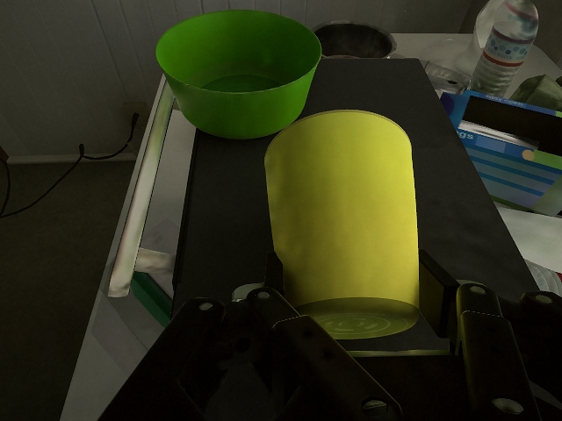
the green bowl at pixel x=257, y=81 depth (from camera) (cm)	31.6
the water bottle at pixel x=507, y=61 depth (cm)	54.5
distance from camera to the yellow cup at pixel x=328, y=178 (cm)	14.4
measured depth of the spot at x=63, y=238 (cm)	133.5
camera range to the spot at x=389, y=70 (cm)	33.5
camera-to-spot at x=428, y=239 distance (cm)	21.8
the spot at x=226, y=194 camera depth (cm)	23.5
